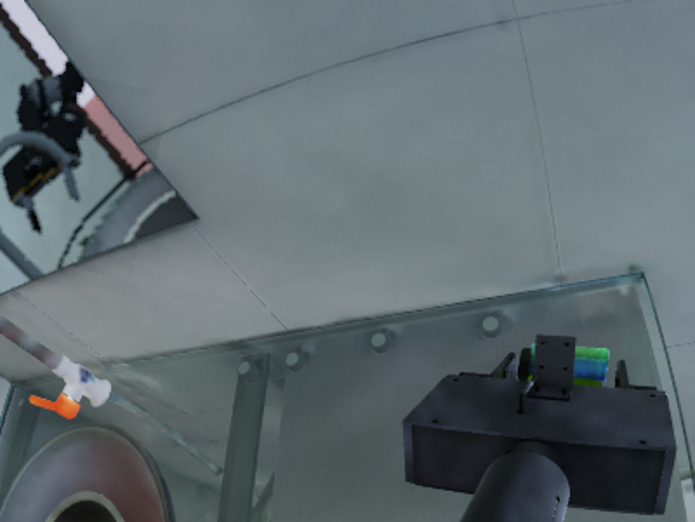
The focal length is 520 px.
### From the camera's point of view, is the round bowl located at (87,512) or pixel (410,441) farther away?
round bowl located at (87,512)

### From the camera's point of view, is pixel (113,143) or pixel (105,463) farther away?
pixel (105,463)

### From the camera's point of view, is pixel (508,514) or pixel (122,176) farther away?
pixel (122,176)

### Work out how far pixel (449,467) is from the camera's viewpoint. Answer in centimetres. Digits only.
27.9

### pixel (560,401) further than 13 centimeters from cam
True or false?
True

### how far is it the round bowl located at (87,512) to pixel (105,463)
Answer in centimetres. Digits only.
7.7

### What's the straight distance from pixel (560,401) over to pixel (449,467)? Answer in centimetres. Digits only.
8.2

